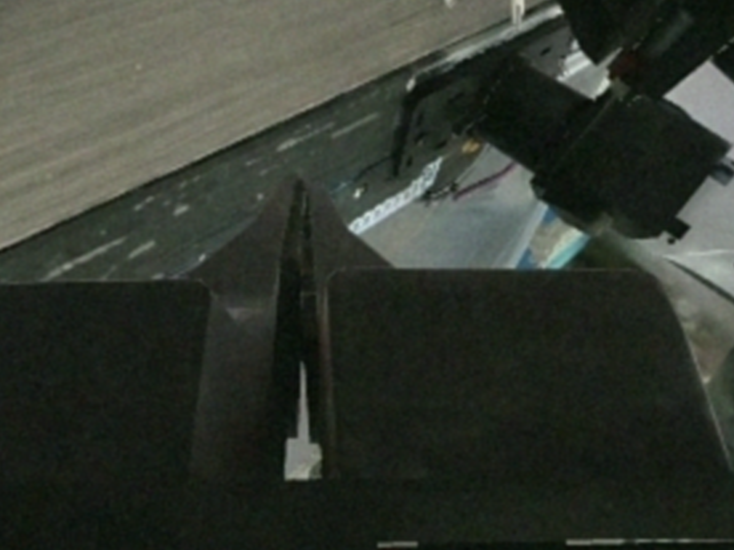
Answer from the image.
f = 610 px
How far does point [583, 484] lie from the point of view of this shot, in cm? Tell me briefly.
From the viewpoint of this photo, point [583, 484] is 3.3 cm away.
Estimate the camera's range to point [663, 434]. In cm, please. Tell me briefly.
Measured from the camera, point [663, 434] is 3.6 cm away.
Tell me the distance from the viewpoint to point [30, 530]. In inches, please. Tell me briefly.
The distance between the lens and point [30, 530] is 1.2 in.
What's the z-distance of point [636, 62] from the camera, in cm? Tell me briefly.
The estimated depth of point [636, 62] from the camera is 21.0 cm.
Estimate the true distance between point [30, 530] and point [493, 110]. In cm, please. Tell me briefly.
Point [30, 530] and point [493, 110] sit about 41.5 cm from each other.
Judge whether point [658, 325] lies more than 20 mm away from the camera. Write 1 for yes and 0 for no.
1
